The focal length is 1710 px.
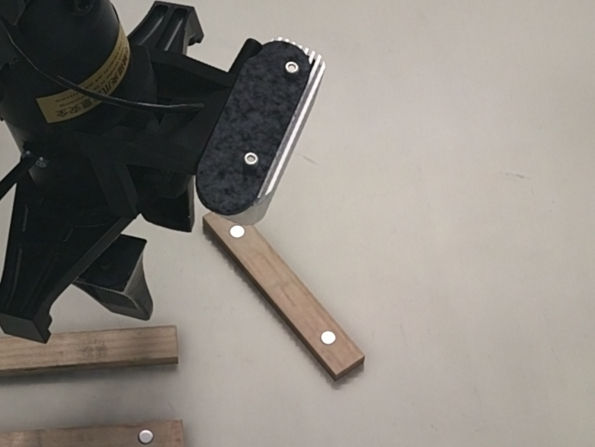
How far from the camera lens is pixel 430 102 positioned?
2.971 ft

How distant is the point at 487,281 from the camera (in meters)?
0.848

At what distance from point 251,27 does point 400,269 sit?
169 mm

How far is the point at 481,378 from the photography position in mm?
818

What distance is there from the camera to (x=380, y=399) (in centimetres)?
81.0

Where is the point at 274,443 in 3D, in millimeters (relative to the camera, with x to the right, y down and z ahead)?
(-11, 102, 795)

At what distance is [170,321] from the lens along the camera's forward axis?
828 mm

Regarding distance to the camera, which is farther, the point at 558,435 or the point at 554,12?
the point at 554,12

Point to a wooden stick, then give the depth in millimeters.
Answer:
(332, 353), 814 millimeters

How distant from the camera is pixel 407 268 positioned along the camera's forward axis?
2.788 ft

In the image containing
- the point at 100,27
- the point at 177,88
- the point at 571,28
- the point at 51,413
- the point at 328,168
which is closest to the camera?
the point at 100,27

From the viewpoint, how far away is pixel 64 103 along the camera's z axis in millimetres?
637

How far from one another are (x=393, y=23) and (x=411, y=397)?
22.8 cm

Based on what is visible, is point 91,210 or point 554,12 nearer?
point 91,210

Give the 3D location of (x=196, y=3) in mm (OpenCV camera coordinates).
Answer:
(-55, -120, 935)

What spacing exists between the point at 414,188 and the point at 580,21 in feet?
0.484

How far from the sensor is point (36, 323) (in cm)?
67.1

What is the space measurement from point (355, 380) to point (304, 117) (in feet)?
0.611
